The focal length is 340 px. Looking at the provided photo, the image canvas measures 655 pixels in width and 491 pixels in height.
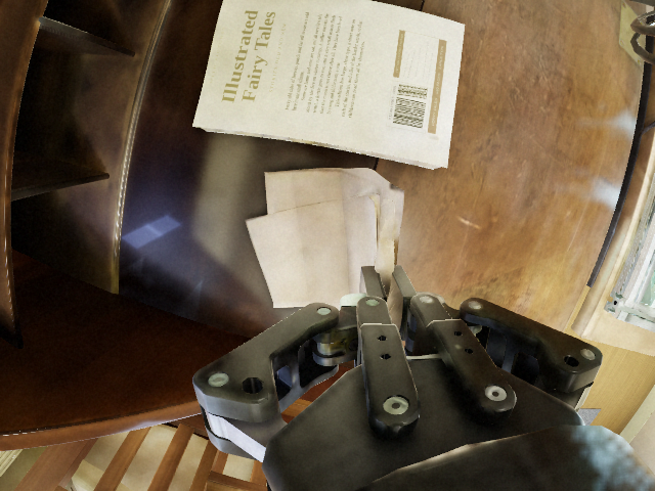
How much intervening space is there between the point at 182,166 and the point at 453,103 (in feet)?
0.771

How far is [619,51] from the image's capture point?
0.847 ft

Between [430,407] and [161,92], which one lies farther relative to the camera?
[161,92]

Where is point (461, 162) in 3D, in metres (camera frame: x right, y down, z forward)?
(0.121, -0.075, 0.283)

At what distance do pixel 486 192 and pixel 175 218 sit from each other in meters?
0.294

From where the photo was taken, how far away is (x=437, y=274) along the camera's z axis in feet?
1.035

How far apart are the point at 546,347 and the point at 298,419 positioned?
0.080m

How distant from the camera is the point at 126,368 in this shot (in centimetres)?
22.2

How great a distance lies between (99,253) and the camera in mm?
298

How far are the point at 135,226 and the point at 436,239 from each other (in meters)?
0.289

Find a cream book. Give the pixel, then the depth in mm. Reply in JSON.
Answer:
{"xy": [258, 58], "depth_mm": 231}

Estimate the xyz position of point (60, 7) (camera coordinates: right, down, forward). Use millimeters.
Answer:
(-293, -261, 220)

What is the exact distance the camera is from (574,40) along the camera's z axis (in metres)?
0.252

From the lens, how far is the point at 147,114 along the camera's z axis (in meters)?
0.263

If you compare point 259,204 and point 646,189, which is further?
point 646,189

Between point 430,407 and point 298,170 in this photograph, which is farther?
point 298,170

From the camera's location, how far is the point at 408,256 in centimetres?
30.5

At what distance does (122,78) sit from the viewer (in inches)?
9.81
